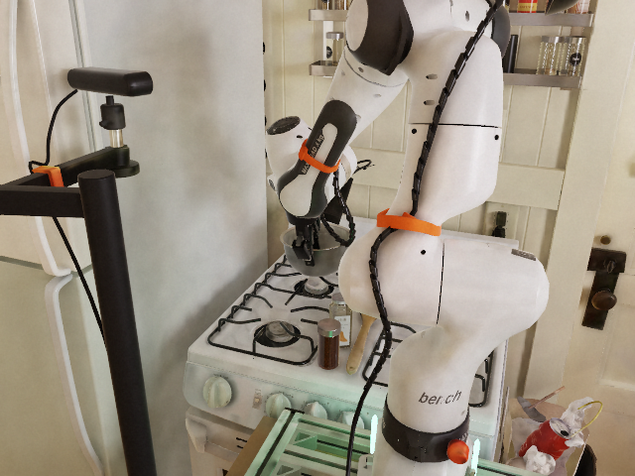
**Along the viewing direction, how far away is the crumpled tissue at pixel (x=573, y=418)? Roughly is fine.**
About 128 cm

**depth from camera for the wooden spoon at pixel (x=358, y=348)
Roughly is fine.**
About 113 cm

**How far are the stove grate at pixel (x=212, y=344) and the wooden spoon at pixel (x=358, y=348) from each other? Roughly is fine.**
About 30 cm

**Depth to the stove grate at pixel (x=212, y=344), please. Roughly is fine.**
About 116 cm

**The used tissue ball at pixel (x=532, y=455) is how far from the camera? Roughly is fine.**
About 122 cm

